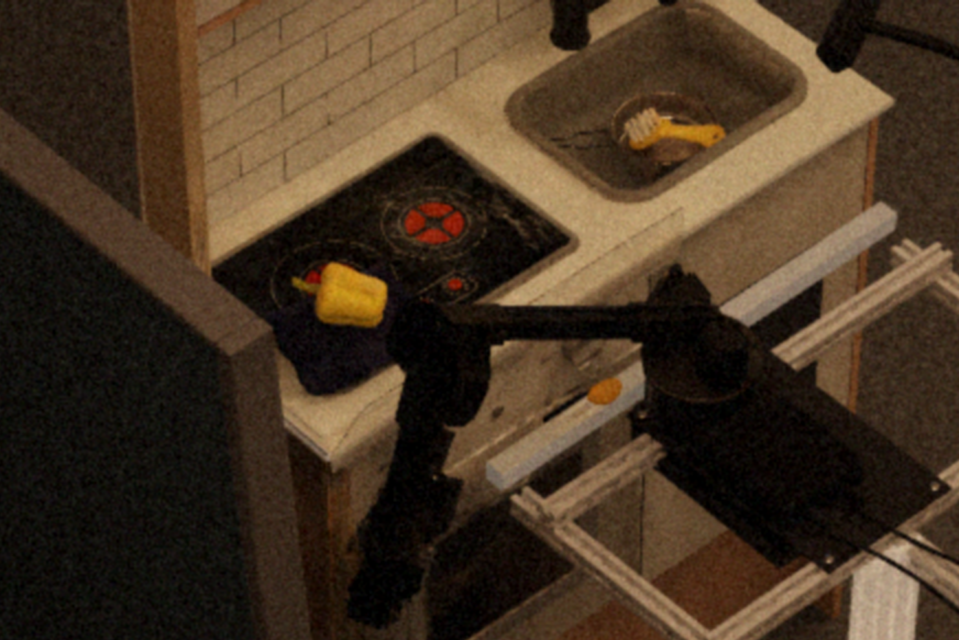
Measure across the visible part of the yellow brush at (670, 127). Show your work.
True size ≈ 8.4 cm
Edge pixels: (625, 129), (719, 126)
Size in pixels = sqrt((719 - 625)^2 + (129 - 126)^2) = 94 px
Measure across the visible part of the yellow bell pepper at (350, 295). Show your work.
True size ≈ 7.3 cm
Edge pixels: (301, 290), (386, 299)
Size in pixels = sqrt((386 - 301)^2 + (299 - 290)^2) = 85 px
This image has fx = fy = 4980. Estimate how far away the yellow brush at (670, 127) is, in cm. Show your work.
Distance from the camera = focal length * true size / size in pixels = 4980 * 8.4 / 94 = 445.0 cm
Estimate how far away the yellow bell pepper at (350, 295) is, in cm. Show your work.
Distance from the camera = focal length * true size / size in pixels = 4980 * 7.3 / 85 = 427.7 cm
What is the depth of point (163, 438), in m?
3.853
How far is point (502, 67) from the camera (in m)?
4.435
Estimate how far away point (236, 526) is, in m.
3.840
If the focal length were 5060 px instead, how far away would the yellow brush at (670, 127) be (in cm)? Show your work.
Distance from the camera = focal length * true size / size in pixels = 5060 * 8.4 / 94 = 452.2 cm
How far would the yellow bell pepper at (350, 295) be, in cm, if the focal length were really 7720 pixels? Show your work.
Distance from the camera = focal length * true size / size in pixels = 7720 * 7.3 / 85 = 663.0 cm
